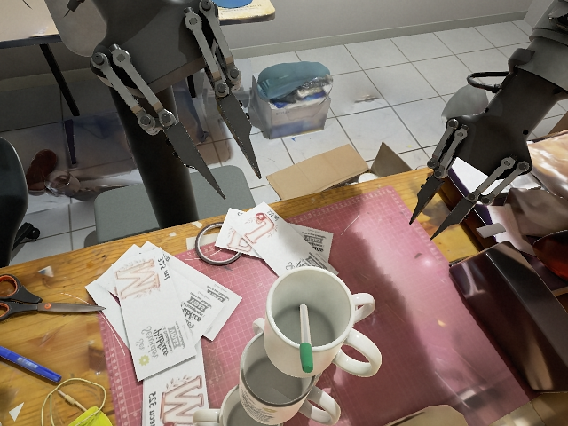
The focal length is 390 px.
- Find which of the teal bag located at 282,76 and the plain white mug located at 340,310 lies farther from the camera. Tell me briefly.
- The teal bag lies farther out.
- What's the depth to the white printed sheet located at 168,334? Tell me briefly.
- Estimated at 0.6m.
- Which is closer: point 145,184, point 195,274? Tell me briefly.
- Point 195,274 is the nearer one.
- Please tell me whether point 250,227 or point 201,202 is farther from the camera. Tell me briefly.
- The farther one is point 201,202.
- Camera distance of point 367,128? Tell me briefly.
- Approximately 2.1m.
